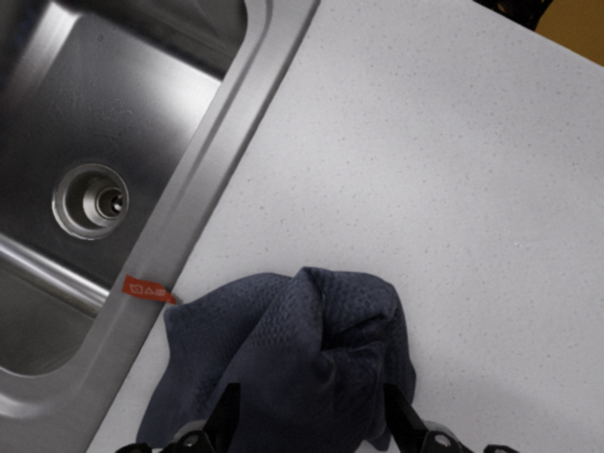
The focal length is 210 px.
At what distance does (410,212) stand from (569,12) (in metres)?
1.84

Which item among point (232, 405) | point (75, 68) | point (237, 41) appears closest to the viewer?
point (232, 405)

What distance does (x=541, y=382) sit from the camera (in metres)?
0.19

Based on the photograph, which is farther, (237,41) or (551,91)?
(237,41)

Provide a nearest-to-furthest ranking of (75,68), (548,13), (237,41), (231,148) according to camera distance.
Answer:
(231,148), (237,41), (75,68), (548,13)

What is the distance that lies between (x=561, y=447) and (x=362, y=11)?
1.397 feet

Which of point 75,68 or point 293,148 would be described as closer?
point 293,148

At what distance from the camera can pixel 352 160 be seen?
0.630 feet

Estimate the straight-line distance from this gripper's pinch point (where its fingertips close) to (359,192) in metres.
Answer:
0.15

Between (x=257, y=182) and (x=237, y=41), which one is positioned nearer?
(x=257, y=182)

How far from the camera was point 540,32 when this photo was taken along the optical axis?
41.83 inches

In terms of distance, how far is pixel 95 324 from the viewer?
0.640 feet

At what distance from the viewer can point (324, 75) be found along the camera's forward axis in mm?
193

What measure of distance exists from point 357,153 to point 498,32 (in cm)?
16.8

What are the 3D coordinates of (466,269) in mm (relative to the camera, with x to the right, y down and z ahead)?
(147, 38, 190)

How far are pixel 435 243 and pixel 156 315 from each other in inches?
10.12

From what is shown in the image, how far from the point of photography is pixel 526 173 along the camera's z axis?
0.627 feet

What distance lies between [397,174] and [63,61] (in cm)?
50.5

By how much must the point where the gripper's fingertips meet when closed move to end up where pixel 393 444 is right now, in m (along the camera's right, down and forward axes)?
(0.075, 0.089, 0.050)

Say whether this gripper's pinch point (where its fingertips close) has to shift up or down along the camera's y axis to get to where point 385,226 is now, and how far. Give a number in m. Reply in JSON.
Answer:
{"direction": "up", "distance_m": 0.104}

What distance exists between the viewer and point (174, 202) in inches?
7.69

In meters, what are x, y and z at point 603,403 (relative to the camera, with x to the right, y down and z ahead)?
(0.265, 0.156, 0.188)

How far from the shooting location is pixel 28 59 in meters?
0.31

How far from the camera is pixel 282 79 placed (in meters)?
0.19

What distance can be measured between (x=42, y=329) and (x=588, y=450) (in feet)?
1.82

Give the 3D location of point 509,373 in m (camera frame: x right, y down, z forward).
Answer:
(0.183, 0.130, 0.189)

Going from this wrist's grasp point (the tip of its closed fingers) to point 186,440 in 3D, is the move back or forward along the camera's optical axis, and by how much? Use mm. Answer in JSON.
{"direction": "back", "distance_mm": 55}
